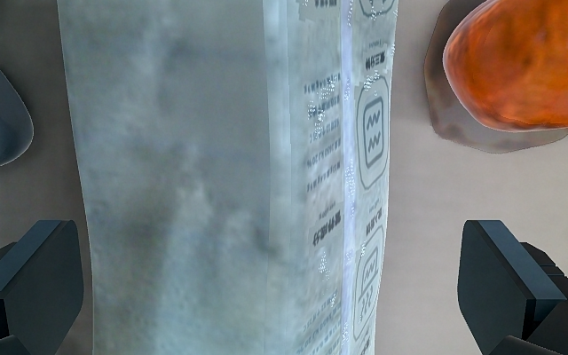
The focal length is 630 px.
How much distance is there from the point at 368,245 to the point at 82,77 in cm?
11.7

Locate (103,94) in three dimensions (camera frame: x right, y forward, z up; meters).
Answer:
(-0.053, 0.187, 0.024)

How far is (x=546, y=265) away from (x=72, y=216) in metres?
0.231

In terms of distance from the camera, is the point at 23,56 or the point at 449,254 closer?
the point at 23,56

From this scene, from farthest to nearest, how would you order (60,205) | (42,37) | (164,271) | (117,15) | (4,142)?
(60,205) → (42,37) → (4,142) → (164,271) → (117,15)

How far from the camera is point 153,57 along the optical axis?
0.577ft

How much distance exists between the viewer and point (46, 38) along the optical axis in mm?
272

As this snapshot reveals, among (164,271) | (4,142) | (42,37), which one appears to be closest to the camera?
(164,271)

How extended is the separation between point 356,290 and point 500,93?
9.1 centimetres

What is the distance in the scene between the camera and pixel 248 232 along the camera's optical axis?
0.179 meters

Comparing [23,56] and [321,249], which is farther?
[23,56]

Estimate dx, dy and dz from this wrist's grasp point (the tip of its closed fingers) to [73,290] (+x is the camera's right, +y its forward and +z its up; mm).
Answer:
(-43, -10, -8)

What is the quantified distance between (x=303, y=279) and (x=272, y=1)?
0.258 ft

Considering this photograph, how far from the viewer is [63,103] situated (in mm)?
281

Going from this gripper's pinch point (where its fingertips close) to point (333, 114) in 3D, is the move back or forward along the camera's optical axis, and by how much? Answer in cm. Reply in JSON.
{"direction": "forward", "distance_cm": 3.8}

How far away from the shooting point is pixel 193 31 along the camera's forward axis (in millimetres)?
167

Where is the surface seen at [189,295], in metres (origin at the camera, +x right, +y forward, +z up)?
(-0.029, 0.196, -0.036)

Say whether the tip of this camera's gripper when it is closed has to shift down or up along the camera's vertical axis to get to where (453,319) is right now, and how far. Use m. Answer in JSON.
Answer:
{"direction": "down", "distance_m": 0.056}

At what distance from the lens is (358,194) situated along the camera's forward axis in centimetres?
21.7

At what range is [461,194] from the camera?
0.301 m

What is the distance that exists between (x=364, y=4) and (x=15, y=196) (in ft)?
0.613

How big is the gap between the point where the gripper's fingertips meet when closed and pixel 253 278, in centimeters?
3.8

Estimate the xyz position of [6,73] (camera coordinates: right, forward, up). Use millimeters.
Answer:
(-121, 276, 45)

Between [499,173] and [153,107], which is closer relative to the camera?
[153,107]

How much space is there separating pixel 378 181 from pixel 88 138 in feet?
0.352

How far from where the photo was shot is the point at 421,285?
0.316 metres

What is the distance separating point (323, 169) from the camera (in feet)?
0.603
